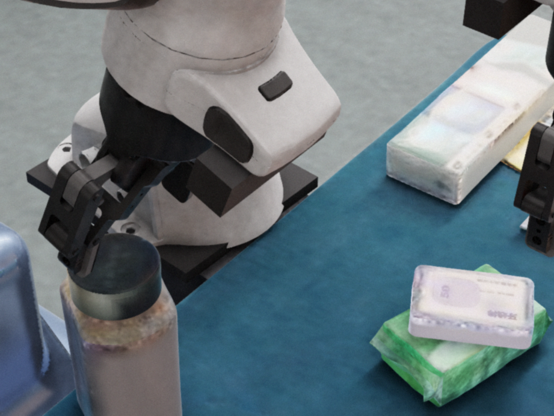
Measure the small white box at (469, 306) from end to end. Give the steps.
True size ≈ 9.2 cm
Edge pixels: (410, 299), (534, 314)
Size in pixels = sqrt((534 - 410)^2 + (314 - 299)^2) = 125 px
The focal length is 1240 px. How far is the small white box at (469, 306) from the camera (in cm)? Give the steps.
Distance from the camera = focal length * true size / size in pixels = 1240 * 9.2 / 125 = 91.3 cm
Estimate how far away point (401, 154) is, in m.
1.117
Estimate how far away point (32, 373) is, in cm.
110.6
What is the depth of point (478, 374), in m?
0.936
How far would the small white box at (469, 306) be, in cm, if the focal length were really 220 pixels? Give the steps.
Distance from the camera = focal length * true size / size in pixels = 220 * 9.2 / 125 = 16.2 cm
